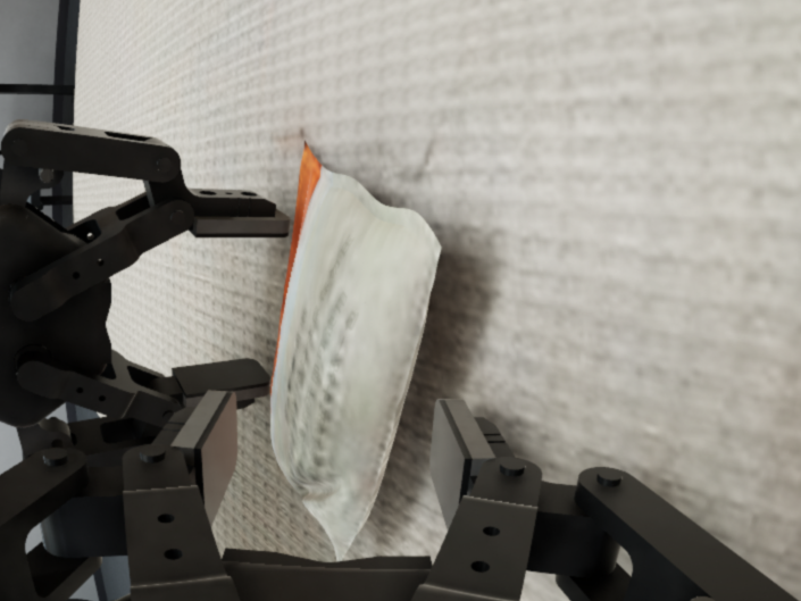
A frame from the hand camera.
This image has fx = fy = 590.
**how far r the fingers from the point at 333,481
[cm] Roughly is fine. Reply in plain English.**
3 cm, roughly.

**Along the direction of approach, how far does the point at 21,335 lie ahead of the tips? [cm] Roughly is fine. Reply in plain English.**
3 cm from the fingertips.

**What distance along the pointing axis separates the jaws from the point at 297,455? [cm] Roughly is fine. Reply in plain English.**
3 cm in the pointing direction.

**Is the gripper more to the left than the point at 297,455 is?**
No

**State the up/down offset of the point at 297,455 from the gripper's pointing line in the end effector's frame. [cm] Roughly is fine. Reply in plain English.**
The point at 297,455 is 2 cm down.

**Which way should you move, and how far in each direction, so you point directly at the point at 21,335? [cm] Roughly is fine. Reply in plain English.**
You'd go 11 cm to the left and 1 cm up.

